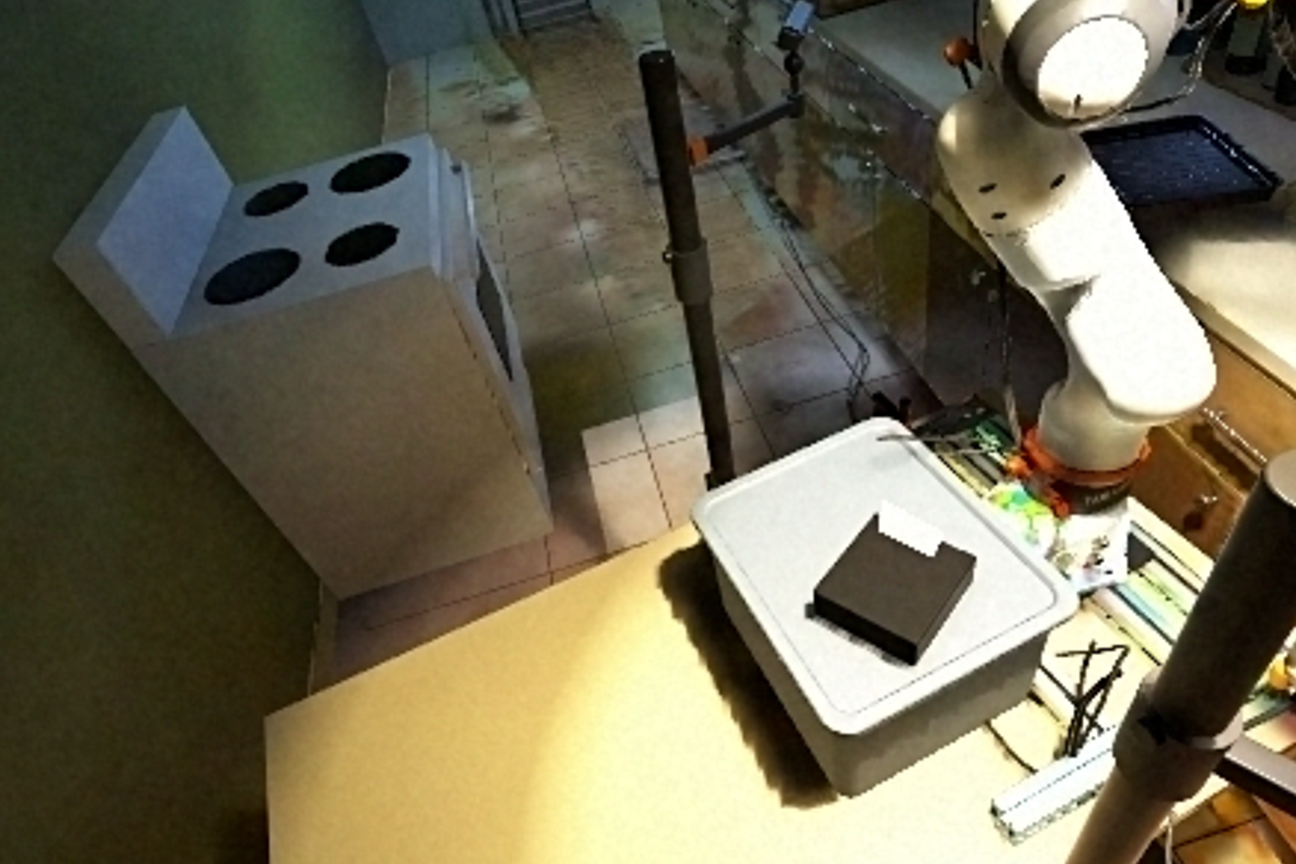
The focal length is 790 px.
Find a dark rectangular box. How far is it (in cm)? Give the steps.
Location: (898, 563)
Endpoints: (858, 637), (931, 527)
Span in pixels = sqrt((931 - 858)^2 + (637 - 527)^2) = 132 px
True span: about 14.2 cm
Depth = focal length * true span / span in pixels = 790 * 14.2 / 132 = 85.0 cm
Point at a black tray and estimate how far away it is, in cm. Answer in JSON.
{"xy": [1137, 214], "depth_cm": 131.2}
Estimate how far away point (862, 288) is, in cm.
258.7
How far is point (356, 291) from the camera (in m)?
1.659
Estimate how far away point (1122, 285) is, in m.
0.768
